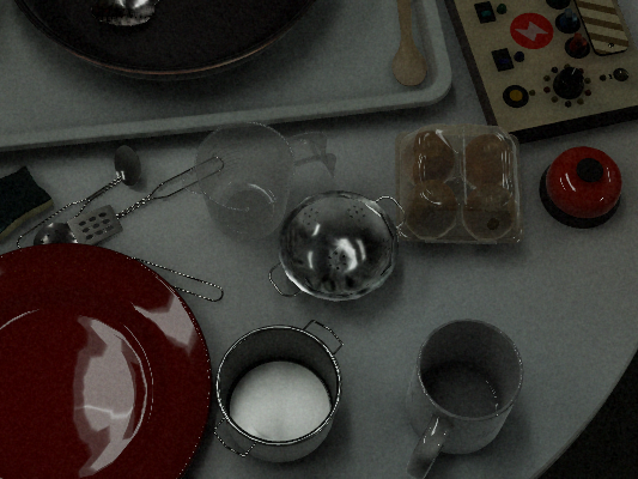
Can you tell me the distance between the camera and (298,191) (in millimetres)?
1103

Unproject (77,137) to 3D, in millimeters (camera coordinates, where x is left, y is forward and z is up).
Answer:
(211, 1086, 89)

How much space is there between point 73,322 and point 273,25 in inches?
13.25

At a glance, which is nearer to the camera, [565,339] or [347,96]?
[565,339]

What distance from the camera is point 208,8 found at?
1170 millimetres

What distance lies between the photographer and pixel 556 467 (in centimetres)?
174.9

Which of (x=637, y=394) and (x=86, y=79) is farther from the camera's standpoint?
(x=637, y=394)

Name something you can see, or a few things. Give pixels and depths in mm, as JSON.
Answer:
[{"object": "grey mug", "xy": [444, 414], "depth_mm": 925}, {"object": "steel colander", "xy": [334, 223], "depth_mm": 1075}, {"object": "wooden spoon", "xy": [411, 68], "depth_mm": 1149}, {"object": "steel pot", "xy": [268, 377], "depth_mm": 1029}, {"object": "dark green sponge", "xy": [20, 188], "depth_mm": 1080}, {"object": "clear plastic measuring cup", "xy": [249, 162], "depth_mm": 1086}]

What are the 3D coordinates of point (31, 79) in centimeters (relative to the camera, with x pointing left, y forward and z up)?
(26.3, 113.9, 14.6)

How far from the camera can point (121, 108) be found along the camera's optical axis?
112.8 centimetres

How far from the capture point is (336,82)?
1.145 metres

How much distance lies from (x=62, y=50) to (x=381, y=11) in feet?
0.985

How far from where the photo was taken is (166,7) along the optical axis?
1169mm

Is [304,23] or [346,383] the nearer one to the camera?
[346,383]

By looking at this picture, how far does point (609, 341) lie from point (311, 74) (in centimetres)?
36.0

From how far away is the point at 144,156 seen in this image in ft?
3.656

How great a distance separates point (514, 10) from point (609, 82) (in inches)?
4.41

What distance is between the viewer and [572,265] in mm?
1079
